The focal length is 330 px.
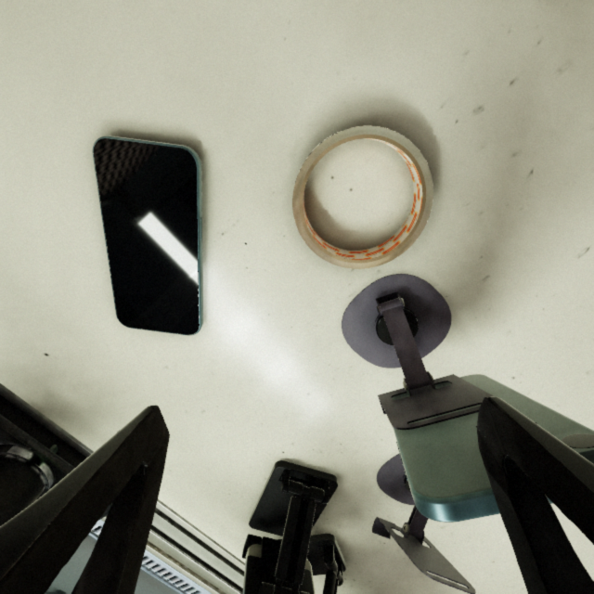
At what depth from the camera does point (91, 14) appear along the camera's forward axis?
0.651ft

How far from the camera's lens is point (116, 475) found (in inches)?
3.03

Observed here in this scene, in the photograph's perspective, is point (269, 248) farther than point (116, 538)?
Yes

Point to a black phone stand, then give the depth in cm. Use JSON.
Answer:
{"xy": [279, 503], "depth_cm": 36.8}

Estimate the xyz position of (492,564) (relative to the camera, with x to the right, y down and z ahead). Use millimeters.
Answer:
(240, 328, 410)

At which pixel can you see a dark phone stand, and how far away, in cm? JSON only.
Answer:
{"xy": [397, 329], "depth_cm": 24.7}

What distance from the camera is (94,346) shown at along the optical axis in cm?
30.2

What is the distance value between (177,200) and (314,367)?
0.575ft

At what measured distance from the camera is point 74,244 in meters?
0.26

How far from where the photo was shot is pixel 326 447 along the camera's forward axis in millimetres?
340

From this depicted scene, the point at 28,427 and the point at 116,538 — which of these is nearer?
the point at 116,538

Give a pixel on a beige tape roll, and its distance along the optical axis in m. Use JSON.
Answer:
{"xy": [393, 140], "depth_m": 0.199}

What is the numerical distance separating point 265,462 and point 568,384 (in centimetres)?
29.4

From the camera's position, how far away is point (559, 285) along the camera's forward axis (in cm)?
25.4

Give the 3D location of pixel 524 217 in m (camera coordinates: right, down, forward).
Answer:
(0.160, -0.056, 0.235)

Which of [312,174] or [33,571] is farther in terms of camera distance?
[312,174]

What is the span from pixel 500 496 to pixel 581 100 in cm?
24.0

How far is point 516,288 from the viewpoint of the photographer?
0.843 feet

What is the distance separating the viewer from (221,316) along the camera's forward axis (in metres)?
0.28
